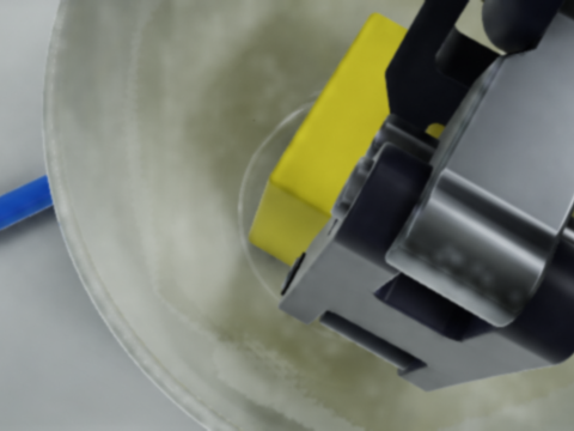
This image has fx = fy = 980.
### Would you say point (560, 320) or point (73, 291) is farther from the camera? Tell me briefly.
That's point (73, 291).

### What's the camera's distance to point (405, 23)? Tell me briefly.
The depth is 26.5 cm.

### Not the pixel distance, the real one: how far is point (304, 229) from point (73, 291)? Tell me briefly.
About 6.9 cm, straight-line.

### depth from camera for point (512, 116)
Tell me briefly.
9.5 cm.

